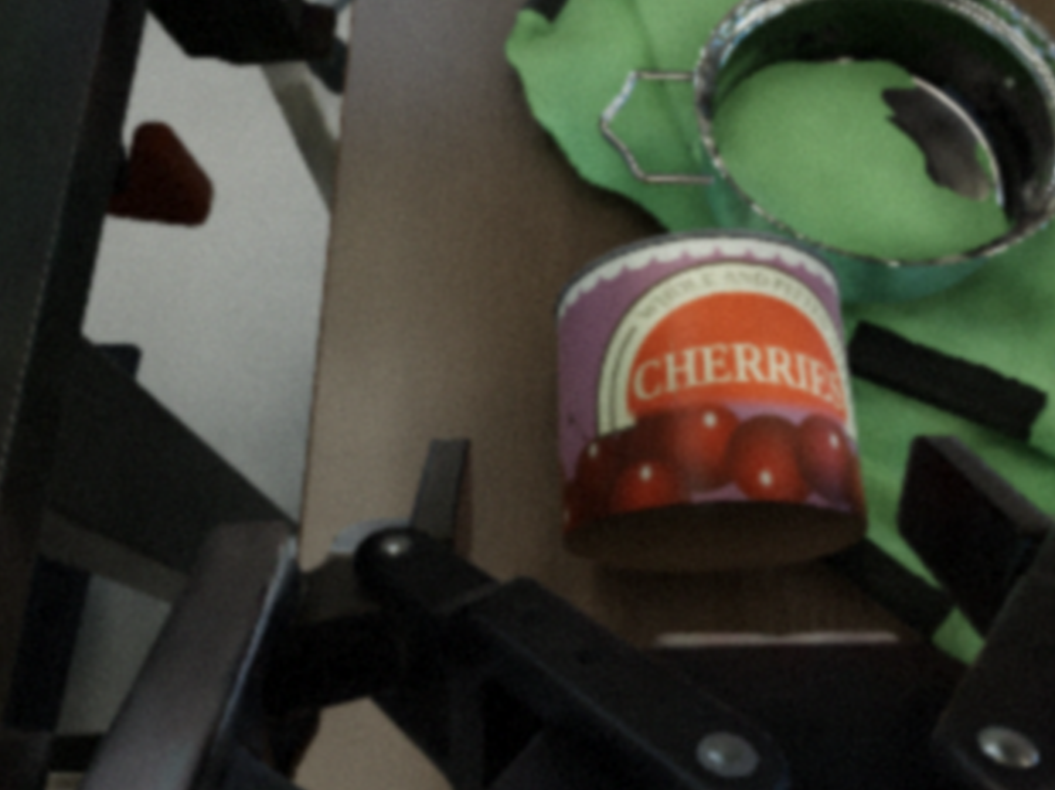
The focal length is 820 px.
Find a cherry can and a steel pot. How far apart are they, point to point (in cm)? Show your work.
Cherry can: at (699, 406), depth ≈ 15.3 cm
Steel pot: at (825, 18), depth ≈ 24.1 cm
Offset across the image ≈ 13.0 cm
Depth offset = 24.1 - 15.3 = 8.8 cm
Total distance = √(offset across the image² + depth offset²) = √(13.0² + 8.8²) = 15.7 cm
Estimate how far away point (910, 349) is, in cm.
21.4
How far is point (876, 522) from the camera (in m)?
0.203
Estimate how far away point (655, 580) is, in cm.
20.6
